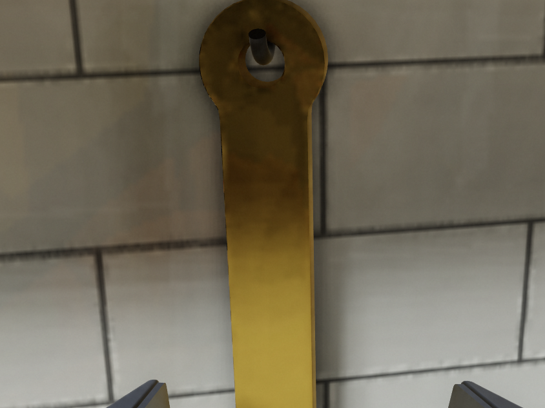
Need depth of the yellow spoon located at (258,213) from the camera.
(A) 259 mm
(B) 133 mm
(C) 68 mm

B

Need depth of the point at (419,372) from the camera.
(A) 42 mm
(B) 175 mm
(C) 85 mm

B

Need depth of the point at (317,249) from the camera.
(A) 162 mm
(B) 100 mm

A

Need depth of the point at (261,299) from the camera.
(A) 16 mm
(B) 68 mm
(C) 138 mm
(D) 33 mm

C

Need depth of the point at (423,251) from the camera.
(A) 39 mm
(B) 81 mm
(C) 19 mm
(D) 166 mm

D

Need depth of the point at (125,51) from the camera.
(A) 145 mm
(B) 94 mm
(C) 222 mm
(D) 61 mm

A

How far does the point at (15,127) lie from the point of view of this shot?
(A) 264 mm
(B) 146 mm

B

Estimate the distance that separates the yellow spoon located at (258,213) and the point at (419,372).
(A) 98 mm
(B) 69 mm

B

